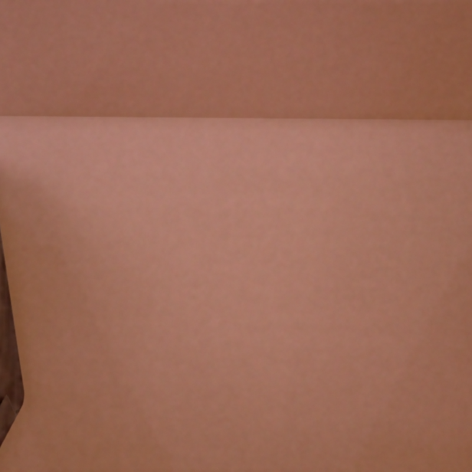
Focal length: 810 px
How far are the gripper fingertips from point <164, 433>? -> About 23 millimetres.
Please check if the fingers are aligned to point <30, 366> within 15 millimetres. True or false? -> False
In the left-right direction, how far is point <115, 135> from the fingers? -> That's 13 millimetres to the left.
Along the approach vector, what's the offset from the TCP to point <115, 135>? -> About 5 millimetres along the axis.
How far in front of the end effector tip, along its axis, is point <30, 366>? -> Something like 6 millimetres.
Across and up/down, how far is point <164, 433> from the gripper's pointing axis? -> The alignment correction needed for point <164, 433> in the end effector's frame is 11 millimetres to the left and 20 millimetres down.
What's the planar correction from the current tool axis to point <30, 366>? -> It's 24 millimetres to the left and 11 millimetres down.
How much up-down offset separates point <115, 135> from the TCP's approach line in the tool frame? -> Estimate: 13 millimetres up.
